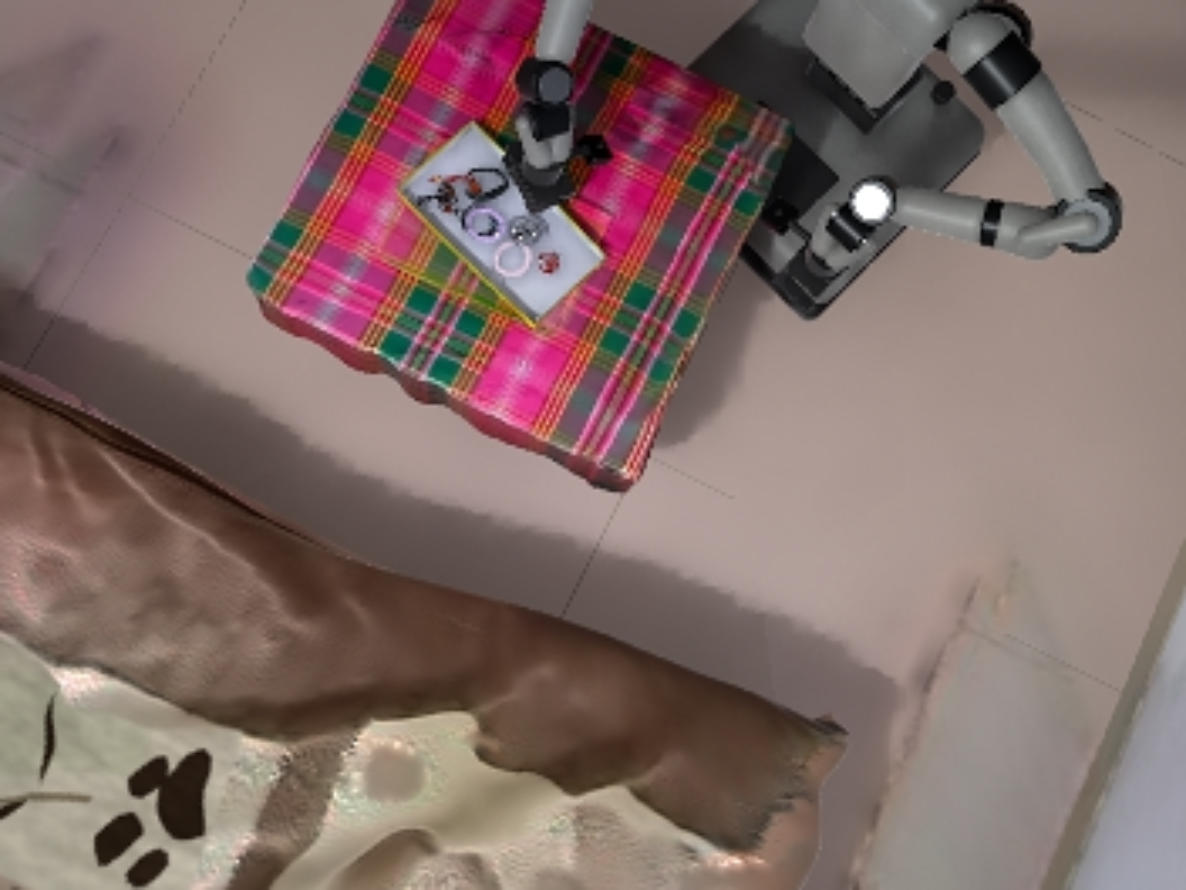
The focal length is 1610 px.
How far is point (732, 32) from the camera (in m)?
2.87
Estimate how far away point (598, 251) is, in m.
2.40
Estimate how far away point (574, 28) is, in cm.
211.0
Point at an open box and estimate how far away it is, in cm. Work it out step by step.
Pixel: (466, 153)
Edge pixels: (431, 155), (568, 292)
Size in pixels = √((568 − 431)² + (292 − 155)²) = 194 px
True size ≈ 28.9 cm
Distance from the camera = focal length × true size ÷ size in pixels = 1610 × 28.9 ÷ 194 = 239.8 cm
